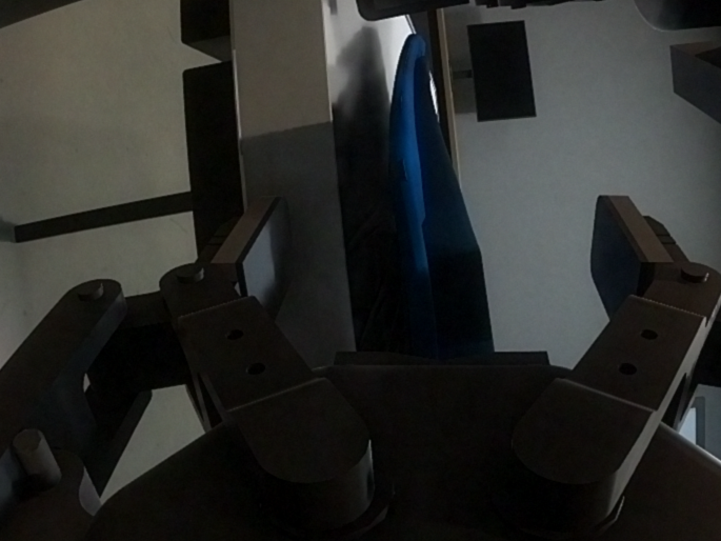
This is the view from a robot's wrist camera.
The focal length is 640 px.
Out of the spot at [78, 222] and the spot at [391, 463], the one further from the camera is the spot at [78, 222].
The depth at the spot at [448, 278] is 13.3 cm.
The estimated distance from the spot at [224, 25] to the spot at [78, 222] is 87.3 cm.
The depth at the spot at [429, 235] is 13.3 cm.
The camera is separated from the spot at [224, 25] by 22.4 cm.
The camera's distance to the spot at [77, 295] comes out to 10.8 cm.
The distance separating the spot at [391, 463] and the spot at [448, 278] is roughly 6.7 cm.
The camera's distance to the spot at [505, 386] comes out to 8.2 cm.
